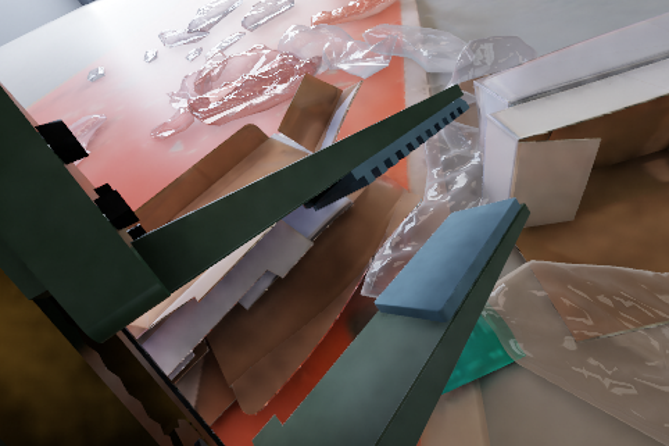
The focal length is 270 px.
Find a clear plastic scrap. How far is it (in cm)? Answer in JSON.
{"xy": [174, 125], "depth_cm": 51.2}
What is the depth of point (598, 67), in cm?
19.6
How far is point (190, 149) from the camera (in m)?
0.478
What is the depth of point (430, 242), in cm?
8.5
